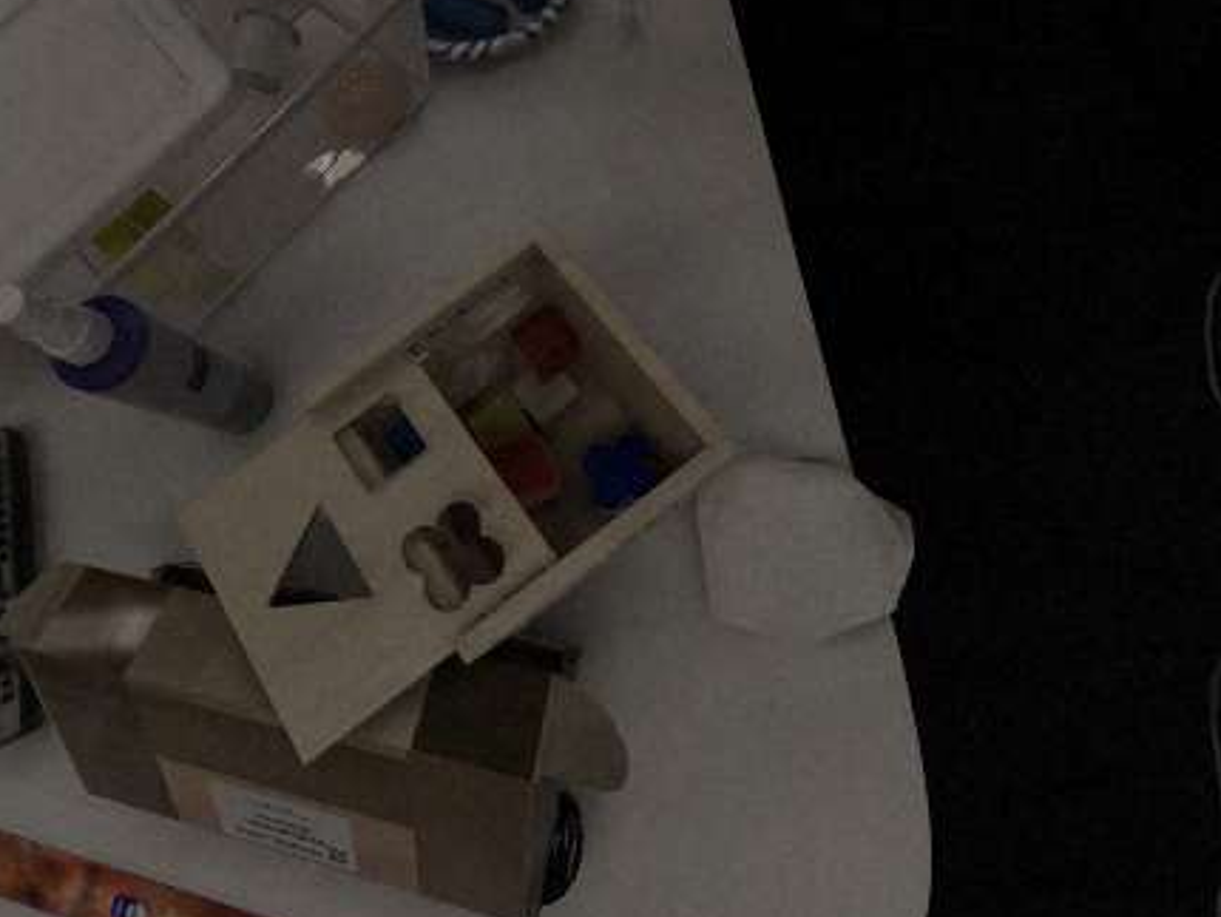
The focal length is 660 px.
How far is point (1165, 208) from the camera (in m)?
1.134
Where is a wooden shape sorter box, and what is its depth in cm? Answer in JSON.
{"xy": [464, 498], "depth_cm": 29.1}
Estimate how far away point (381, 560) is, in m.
0.288
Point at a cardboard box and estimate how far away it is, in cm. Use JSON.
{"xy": [424, 776], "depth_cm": 27.7}
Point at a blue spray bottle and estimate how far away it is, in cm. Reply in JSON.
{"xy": [134, 373], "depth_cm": 33.6}
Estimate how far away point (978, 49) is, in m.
1.269
